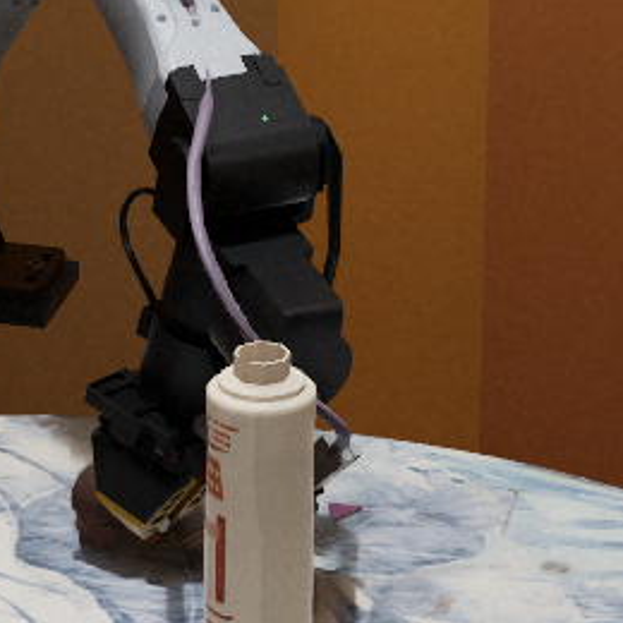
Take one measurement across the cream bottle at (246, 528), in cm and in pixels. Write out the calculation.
Physical span ≈ 5.6 cm
Endpoints: (206, 528), (313, 530)
Span in the image = √((313 − 206)² + (530 − 528)²) = 107 px
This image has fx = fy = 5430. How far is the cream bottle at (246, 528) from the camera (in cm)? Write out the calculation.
Distance from the camera = focal length × physical span / span in the image = 5430 × 5.6 / 107 = 284.2 cm
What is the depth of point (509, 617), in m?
2.973
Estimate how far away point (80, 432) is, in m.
3.188
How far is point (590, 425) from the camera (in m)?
3.670
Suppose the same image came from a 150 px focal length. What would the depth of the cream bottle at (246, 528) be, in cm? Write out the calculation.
Distance from the camera = focal length × physical span / span in the image = 150 × 5.6 / 107 = 7.9 cm
